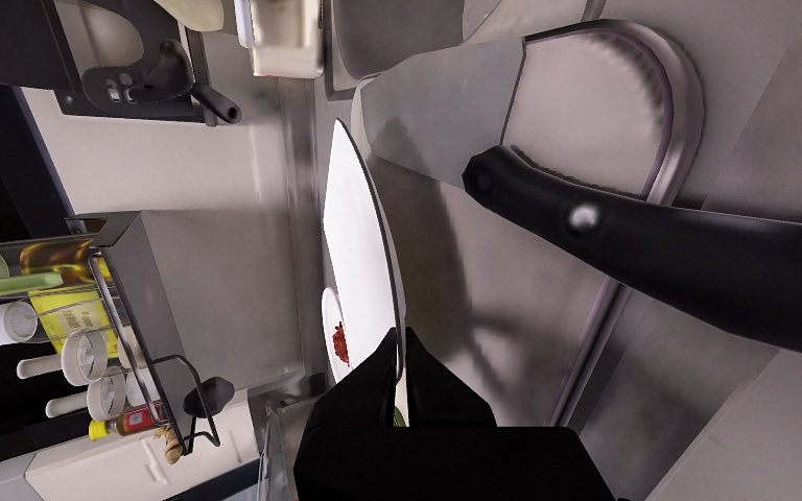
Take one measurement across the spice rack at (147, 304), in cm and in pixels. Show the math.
True span: about 41.2 cm
Edges: (109, 211), (210, 441)
Apparent span = sqrt((210 - 109)^2 + (441 - 211)^2) = 251 px
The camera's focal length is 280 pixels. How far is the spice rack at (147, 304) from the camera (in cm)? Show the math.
Depth = focal length * true span / apparent span = 280 * 41.2 / 251 = 46.0 cm
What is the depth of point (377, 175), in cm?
24.5
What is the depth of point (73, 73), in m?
0.346
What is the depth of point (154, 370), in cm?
41.0
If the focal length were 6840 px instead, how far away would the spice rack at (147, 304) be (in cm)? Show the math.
Depth = focal length * true span / apparent span = 6840 * 41.2 / 251 = 1122.7 cm
